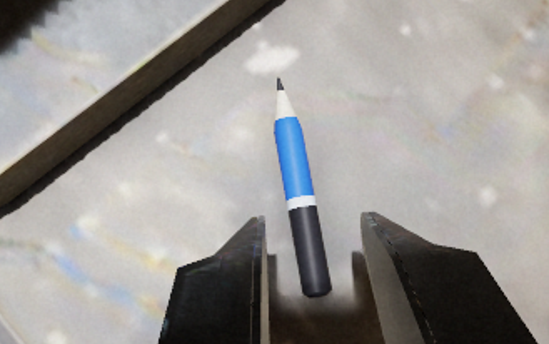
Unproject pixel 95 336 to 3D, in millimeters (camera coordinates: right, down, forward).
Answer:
(-43, 40, 164)

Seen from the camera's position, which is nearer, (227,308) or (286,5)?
(227,308)

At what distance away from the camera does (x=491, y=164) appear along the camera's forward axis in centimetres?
18.4

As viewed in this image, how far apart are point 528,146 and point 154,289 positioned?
0.354 ft

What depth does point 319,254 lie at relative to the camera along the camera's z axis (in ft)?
0.55

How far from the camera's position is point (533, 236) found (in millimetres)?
181

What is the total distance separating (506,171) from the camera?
0.18 metres

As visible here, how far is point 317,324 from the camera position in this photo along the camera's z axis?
0.558ft

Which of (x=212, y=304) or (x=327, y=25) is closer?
(x=212, y=304)

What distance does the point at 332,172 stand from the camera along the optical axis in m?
0.18

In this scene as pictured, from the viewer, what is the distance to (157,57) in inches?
6.34

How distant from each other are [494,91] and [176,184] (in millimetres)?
92

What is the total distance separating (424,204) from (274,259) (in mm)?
43

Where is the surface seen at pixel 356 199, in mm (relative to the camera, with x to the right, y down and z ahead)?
(22, 7, 178)

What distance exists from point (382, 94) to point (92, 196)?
0.08m

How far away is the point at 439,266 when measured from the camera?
9.6 cm

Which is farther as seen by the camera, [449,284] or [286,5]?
[286,5]
